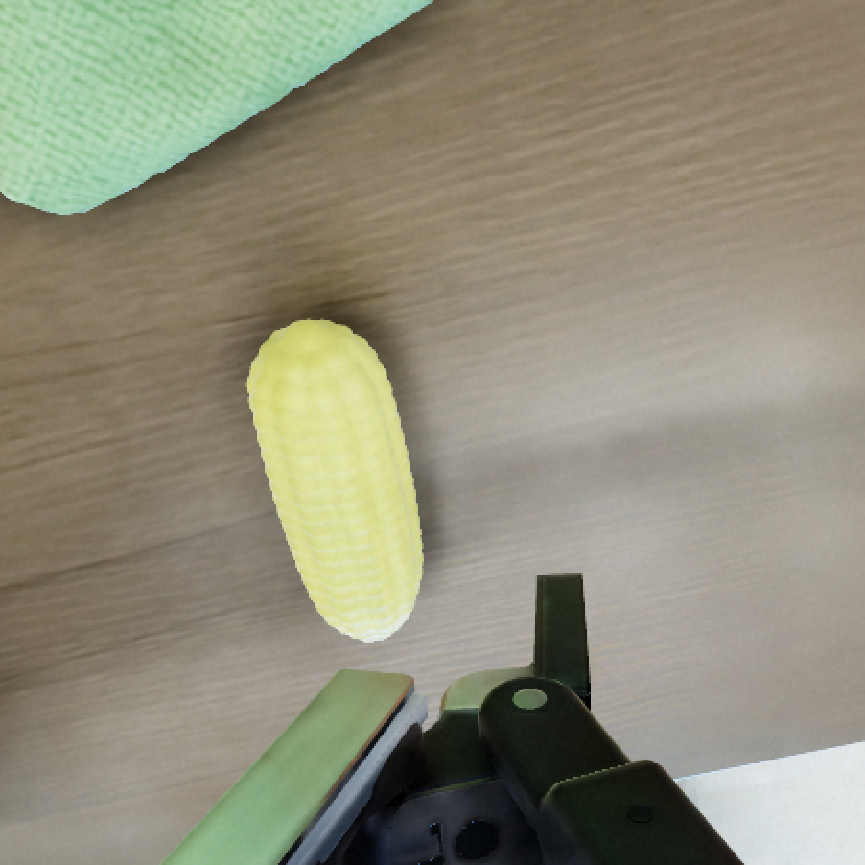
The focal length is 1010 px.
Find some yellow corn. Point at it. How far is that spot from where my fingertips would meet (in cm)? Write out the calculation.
Where the fingertips would meet: pixel (736, 615), depth ≈ 16.8 cm
Yellow corn: pixel (309, 449), depth ≈ 21.6 cm
Forward = object depth - fingertip depth = 21.6 - 16.8 = 4.8 cm
Right of the fingertips ≈ -8.1 cm
Down from the fingertips ≈ -2.8 cm
Total distance = √(forward² + right² + down²) = √(4.8² + (-8.1)² + (-2.8)²) = 9.8 cm
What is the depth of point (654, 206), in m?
0.221
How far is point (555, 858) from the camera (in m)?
0.097
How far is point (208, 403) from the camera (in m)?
0.244
